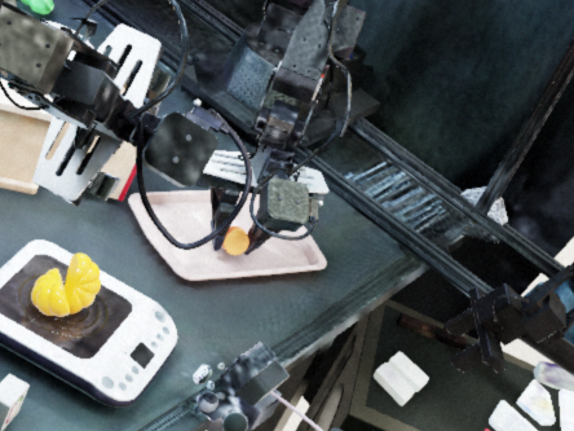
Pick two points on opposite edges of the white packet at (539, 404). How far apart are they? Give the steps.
Physical size ≈ 5.8 cm
Edge pixels: (524, 391), (555, 418)
Apparent size = √((555 − 524)² + (418 − 391)²) = 41 px
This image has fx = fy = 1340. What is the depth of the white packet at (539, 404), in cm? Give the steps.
Depth = focal length × physical size / apparent size = 1340 × 5.8 / 41 = 189.6 cm
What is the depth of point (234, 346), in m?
1.429
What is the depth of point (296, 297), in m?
1.548
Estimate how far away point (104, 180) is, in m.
1.121
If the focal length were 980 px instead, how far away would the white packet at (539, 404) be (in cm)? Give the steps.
Depth = focal length × physical size / apparent size = 980 × 5.8 / 41 = 138.6 cm
